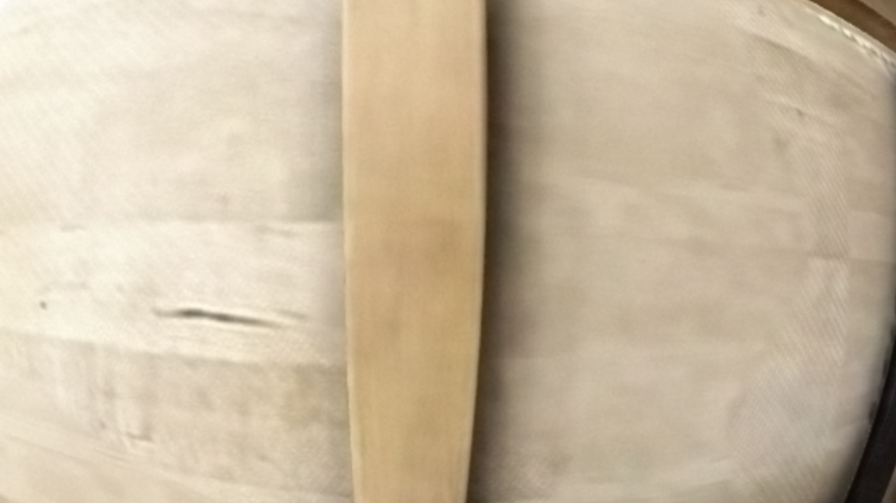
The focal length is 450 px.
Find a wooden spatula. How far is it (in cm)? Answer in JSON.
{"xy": [407, 322], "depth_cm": 7.3}
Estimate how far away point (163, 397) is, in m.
0.10
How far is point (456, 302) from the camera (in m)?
0.07
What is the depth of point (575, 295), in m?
0.10
